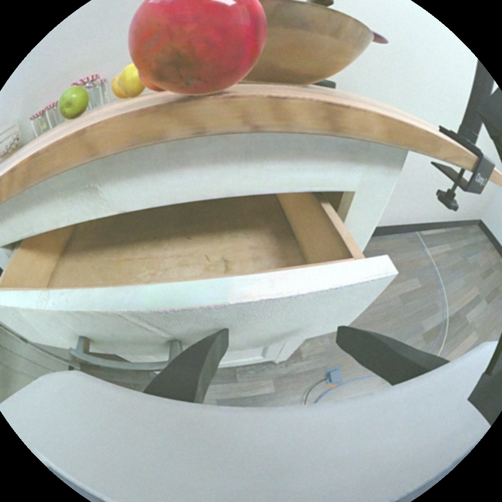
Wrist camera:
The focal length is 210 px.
Report fingertip-to-pixel (316, 80) range. Use inches. Roughly is fine. Leave out the unit.
14

Report fingertip-to-pixel (140, 269) range. Use inches. Roughly is fine. Leave out the unit.
8

Report fingertip-to-pixel (183, 226) range. Use inches. Roughly is fine. Leave out the unit.
9

